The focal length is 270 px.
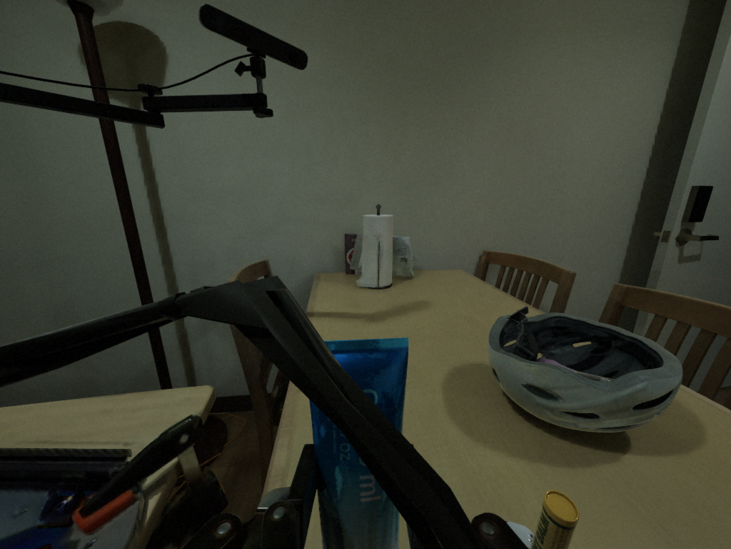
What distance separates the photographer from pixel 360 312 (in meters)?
0.85

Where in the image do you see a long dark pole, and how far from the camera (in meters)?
(128,229), 0.988 meters

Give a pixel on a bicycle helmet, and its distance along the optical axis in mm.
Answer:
(520, 374), 391 mm

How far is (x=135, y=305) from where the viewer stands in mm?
1274

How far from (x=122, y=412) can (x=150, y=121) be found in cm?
50.4

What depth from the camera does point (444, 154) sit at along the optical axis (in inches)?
49.82

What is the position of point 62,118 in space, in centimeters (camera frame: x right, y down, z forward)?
(-118.9, -61.2, 105.9)

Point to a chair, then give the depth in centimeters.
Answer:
(620, 297), 80.0 centimeters

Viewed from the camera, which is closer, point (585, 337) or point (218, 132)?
point (585, 337)

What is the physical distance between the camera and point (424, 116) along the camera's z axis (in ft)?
3.98

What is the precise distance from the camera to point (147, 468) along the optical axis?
0.27 meters

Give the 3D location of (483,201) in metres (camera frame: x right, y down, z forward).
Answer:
(0.589, -0.364, 1.345)

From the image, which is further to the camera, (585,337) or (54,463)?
(585,337)

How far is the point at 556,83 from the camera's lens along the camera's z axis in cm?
124.4

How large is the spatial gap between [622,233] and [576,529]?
1758 mm

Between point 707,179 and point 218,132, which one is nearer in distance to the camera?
point 218,132

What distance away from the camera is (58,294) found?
1.22 meters

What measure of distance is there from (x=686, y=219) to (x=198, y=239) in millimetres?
2244

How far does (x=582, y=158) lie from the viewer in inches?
53.10

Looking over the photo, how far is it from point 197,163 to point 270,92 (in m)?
0.43
